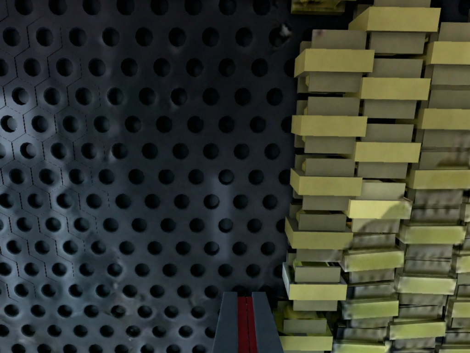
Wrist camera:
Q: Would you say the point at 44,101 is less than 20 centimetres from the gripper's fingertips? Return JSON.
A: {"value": true}
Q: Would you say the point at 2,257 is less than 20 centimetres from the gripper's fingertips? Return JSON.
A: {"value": true}
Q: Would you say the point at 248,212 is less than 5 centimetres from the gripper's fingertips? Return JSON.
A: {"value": true}
